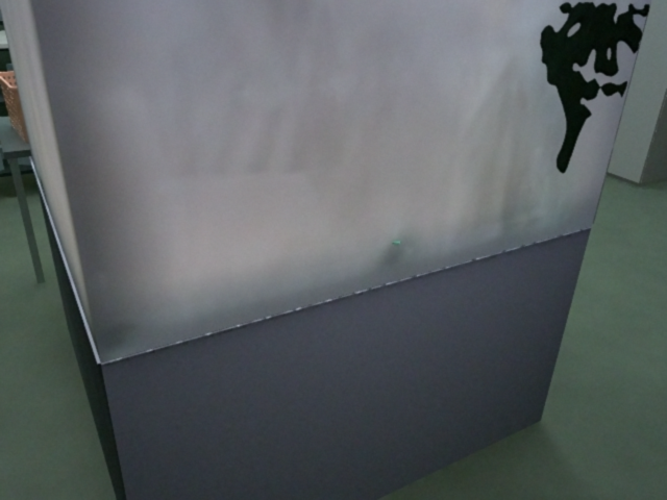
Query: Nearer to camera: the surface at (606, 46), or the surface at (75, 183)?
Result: surface at (75, 183)
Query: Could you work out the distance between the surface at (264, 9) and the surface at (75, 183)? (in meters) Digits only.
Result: 0.374
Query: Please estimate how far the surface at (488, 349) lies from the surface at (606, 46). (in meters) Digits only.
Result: 0.778
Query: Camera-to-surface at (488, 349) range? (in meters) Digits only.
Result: 1.520
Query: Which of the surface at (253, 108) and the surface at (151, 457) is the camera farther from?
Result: surface at (151, 457)
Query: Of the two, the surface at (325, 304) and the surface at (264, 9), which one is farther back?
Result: surface at (325, 304)
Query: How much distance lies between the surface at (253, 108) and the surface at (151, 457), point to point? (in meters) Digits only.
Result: 0.685
